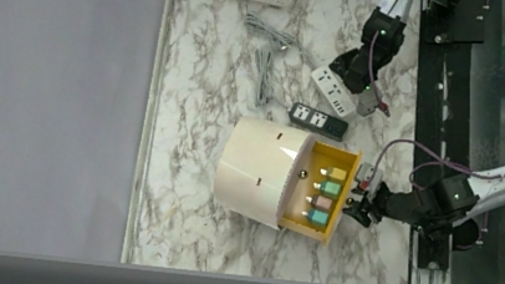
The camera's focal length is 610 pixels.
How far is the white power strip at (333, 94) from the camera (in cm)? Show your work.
Real span ≈ 16.8 cm
Edges: (315, 68), (350, 118)
Span in the image = sqrt((350 - 315)^2 + (118 - 68)^2) = 61 px
Distance from the camera = focal length * real span / span in the image = 610 * 16.8 / 61 = 168.0 cm
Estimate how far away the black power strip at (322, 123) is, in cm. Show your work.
Real span ≈ 17.7 cm
Edges: (287, 109), (346, 133)
Span in the image = sqrt((346 - 287)^2 + (133 - 109)^2) = 64 px
Distance from the camera = focal length * real span / span in the image = 610 * 17.7 / 64 = 168.7 cm
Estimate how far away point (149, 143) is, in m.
1.739
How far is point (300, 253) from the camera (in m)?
1.539
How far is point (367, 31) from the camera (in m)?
1.315
